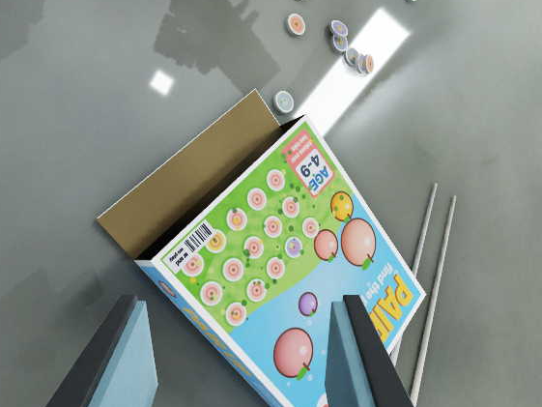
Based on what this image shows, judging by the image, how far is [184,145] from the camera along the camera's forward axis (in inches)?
11.16

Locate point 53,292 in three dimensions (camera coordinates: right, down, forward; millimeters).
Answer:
(-123, 50, 230)

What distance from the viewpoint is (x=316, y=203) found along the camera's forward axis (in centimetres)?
29.4

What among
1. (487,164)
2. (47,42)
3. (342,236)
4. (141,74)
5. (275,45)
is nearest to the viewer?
(47,42)

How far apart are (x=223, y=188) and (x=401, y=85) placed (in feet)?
0.745

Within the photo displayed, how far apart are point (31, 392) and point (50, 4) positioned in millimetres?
222

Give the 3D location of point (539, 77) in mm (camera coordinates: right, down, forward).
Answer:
(360, -168, 573)

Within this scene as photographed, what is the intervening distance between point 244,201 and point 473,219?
31.0cm

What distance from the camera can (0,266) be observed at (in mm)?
218

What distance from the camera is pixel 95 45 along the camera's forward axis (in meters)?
0.259

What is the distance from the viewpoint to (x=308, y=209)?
29.0 cm

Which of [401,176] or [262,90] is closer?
[262,90]

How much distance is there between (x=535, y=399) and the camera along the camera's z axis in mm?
490

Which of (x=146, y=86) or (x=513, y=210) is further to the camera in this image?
(x=513, y=210)

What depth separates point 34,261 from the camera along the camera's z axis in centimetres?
22.7

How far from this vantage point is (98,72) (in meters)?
0.258

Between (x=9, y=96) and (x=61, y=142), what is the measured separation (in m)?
0.035
